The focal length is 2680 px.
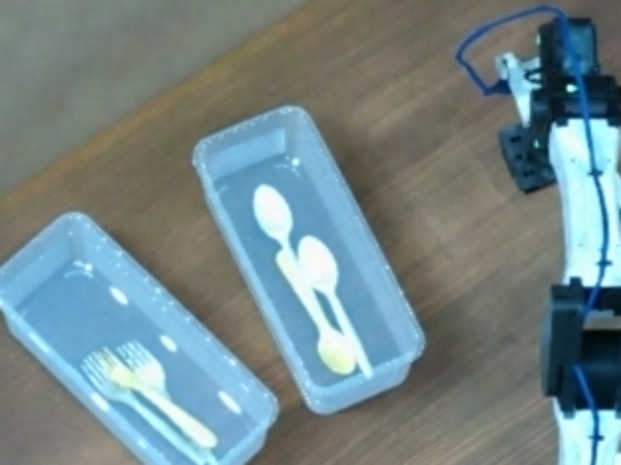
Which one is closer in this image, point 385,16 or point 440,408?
point 440,408

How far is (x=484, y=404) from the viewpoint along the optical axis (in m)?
2.822

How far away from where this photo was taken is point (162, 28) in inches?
111.40

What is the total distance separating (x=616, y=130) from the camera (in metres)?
2.497

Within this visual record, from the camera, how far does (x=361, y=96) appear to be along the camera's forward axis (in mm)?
2968

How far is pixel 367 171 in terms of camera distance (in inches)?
115.34

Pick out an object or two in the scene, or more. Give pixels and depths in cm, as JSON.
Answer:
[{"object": "clear plastic container", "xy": [70, 295], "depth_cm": 285.7}, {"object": "yellow fork", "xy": [124, 380], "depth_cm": 280.9}, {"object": "white spoon", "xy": [269, 199], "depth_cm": 290.2}]

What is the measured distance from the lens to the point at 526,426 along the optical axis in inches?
110.76

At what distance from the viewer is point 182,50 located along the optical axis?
9.530 ft

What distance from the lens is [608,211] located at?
96.51 inches

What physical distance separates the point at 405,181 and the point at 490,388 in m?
0.255

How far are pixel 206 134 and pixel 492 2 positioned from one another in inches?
14.29

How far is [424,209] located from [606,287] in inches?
20.71

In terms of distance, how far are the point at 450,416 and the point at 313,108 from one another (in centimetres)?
38.8

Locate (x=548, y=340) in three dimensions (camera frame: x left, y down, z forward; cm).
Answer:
(-21.5, 9.8, 243.0)

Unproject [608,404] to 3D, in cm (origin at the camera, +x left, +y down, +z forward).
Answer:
(-27.3, 15.8, 247.1)
